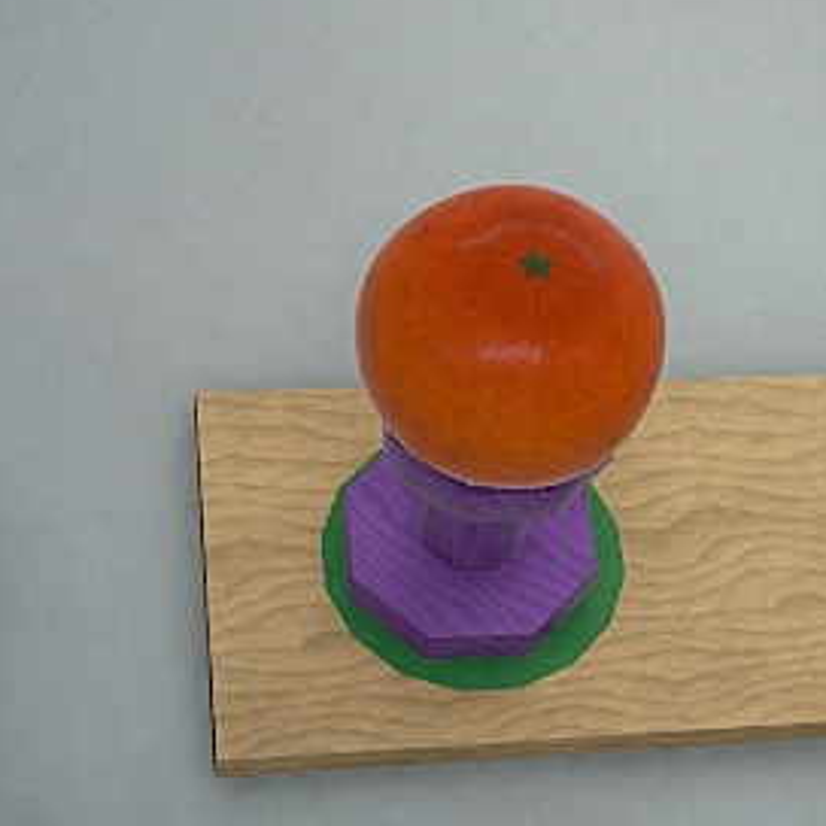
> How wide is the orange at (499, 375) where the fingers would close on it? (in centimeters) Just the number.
7.1
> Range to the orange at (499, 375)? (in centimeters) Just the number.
58.8
